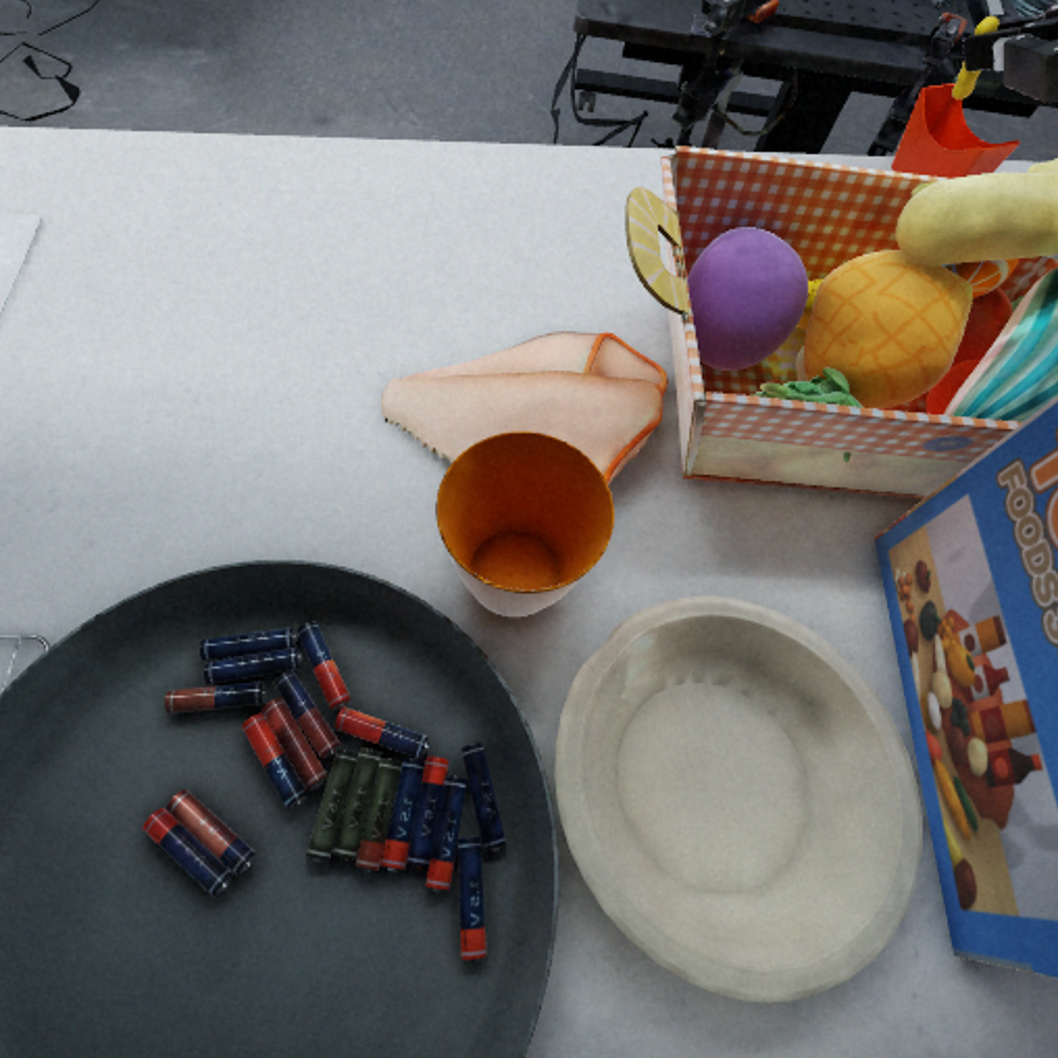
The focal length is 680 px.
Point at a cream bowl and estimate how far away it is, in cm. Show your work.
Position in the image: (794, 852)
Edge pixels: (601, 907), (874, 689)
Size in pixels = sqrt((874 - 601)^2 + (907 - 689)^2) = 349 px
Actual size ≈ 15.5 cm
Distance = focal length * actual size / size in pixels = 680 * 15.5 / 349 = 30.2 cm
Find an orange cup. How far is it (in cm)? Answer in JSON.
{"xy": [527, 552], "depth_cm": 37.6}
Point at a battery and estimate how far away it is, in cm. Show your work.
Position in the image: (325, 667)
Edge pixels: (304, 623), (342, 707)
Size in pixels = sqrt((342 - 304)^2 + (707 - 623)^2) = 92 px
Actual size ≈ 4.5 cm
Distance = focal length * actual size / size in pixels = 680 * 4.5 / 92 = 33.3 cm
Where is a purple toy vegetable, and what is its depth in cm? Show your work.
Position in the image: (742, 292)
Edge pixels: (739, 228), (759, 362)
Size in pixels = sqrt((759 - 739)^2 + (362 - 228)^2) = 135 px
Actual size ≈ 8.0 cm
Distance = focal length * actual size / size in pixels = 680 * 8.0 / 135 = 40.3 cm
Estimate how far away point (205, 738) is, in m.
0.317
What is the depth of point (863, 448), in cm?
35.2
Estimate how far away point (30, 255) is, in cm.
46.2
